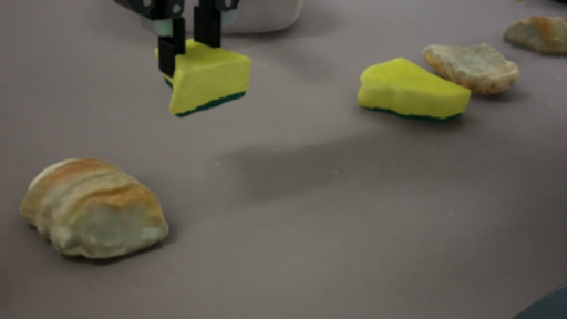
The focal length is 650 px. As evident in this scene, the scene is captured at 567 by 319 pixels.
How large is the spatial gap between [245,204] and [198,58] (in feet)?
0.293

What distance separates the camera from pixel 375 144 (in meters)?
0.471

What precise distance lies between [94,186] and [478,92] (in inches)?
14.43

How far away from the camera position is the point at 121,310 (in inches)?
11.51

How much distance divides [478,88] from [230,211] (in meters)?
0.289

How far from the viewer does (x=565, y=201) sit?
0.419 metres

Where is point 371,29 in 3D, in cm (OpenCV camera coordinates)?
(10.0, -14.8, 74.0)

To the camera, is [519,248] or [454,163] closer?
[519,248]

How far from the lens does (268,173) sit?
420 mm

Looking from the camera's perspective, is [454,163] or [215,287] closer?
[215,287]

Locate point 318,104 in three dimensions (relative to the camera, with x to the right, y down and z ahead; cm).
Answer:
(2.8, -4.5, 52.9)

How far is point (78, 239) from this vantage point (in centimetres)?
31.7

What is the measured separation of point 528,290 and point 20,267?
0.254 m

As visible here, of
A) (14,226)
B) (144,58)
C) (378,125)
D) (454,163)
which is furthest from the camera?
(144,58)

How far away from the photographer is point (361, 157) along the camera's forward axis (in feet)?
1.479

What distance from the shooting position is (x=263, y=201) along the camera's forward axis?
0.389 meters

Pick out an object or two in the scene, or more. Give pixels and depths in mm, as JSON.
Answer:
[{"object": "cream food chunk", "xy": [476, 69], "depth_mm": 575}]

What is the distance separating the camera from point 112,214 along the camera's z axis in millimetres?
328
